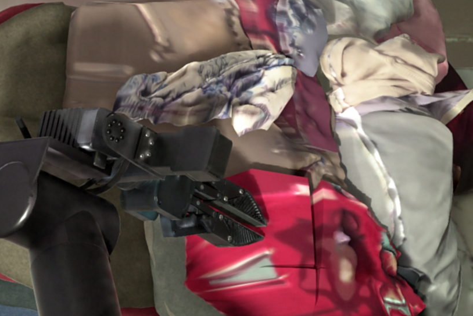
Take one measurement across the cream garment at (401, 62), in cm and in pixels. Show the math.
Actual size ≈ 13.7 cm
Endpoints: (327, 78), (443, 54)
Apparent size = √((443 − 327)² + (78 − 54)²) = 118 px
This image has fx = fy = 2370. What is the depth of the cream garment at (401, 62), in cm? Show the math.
Depth = focal length × actual size ÷ apparent size = 2370 × 13.7 ÷ 118 = 275.2 cm
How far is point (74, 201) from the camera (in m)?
2.275
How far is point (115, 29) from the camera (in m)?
2.619
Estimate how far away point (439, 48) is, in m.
2.802
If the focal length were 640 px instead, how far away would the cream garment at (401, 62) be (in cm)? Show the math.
Depth = focal length × actual size ÷ apparent size = 640 × 13.7 ÷ 118 = 74.3 cm
